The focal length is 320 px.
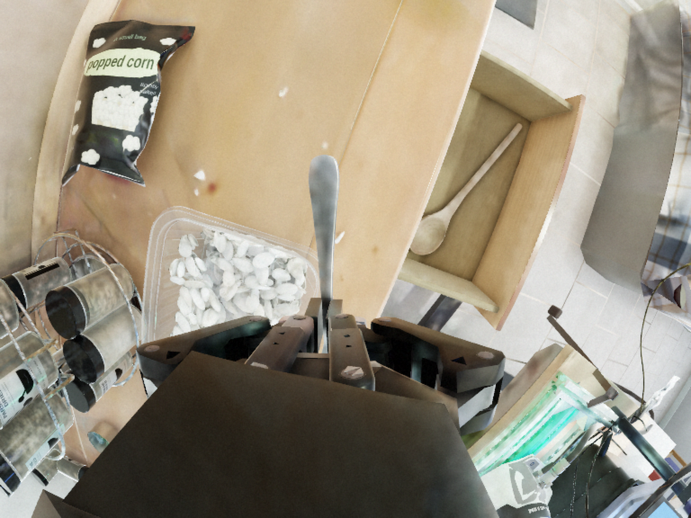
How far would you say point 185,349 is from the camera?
0.312 feet

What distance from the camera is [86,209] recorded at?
10.53 inches

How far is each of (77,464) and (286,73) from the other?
763 millimetres

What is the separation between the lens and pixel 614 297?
4.161ft

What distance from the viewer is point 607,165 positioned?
1.085m

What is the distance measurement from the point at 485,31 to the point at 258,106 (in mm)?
227

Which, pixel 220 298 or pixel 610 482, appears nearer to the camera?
pixel 220 298

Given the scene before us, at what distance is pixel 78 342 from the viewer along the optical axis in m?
0.191

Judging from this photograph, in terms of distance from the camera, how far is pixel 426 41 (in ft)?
0.757

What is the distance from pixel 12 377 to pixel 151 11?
349 mm

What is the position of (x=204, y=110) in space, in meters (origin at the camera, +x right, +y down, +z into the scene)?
(-0.128, -0.135, 0.246)

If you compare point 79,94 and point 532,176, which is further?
point 532,176

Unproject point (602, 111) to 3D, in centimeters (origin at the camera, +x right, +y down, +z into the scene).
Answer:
(119.9, -68.7, 102.1)

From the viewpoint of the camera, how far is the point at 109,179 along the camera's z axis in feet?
0.852

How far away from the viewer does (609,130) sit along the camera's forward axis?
3.424 feet

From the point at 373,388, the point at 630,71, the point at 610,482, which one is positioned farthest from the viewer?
the point at 630,71

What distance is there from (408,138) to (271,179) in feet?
0.406
